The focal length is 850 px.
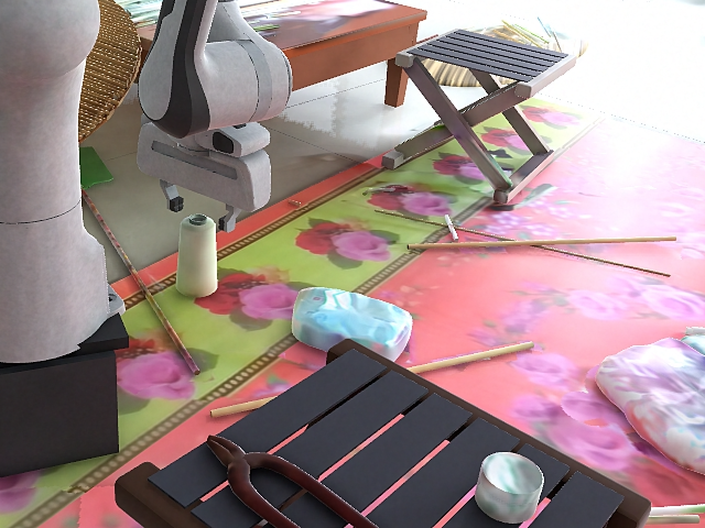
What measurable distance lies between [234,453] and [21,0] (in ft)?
1.151

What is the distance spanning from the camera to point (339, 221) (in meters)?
1.451

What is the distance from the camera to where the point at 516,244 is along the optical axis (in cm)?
142.9

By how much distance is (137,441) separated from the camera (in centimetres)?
92.4

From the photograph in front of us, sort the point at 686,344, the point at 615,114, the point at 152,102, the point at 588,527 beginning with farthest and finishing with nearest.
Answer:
1. the point at 615,114
2. the point at 686,344
3. the point at 152,102
4. the point at 588,527

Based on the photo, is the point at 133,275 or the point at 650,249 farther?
the point at 650,249

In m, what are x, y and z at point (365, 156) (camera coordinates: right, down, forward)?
(0.026, -0.218, 1.727)

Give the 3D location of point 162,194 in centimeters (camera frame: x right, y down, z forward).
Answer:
(-32.9, -12.1, 147.2)

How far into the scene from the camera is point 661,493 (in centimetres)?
94.2

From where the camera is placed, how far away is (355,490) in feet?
1.824

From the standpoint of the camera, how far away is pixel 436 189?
1.616 meters

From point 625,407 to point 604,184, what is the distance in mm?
786

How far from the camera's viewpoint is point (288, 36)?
63.20 inches

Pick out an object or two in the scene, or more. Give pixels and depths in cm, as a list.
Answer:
- white thread cone (192, 259): 116.1 cm
- folding stool (505, 63): 159.7 cm
- dark pliers (230, 455): 56.0 cm

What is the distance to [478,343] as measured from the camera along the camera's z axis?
45.91 inches

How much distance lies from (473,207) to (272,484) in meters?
1.076

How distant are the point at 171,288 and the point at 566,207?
79.0 centimetres

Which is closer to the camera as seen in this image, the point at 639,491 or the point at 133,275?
the point at 639,491
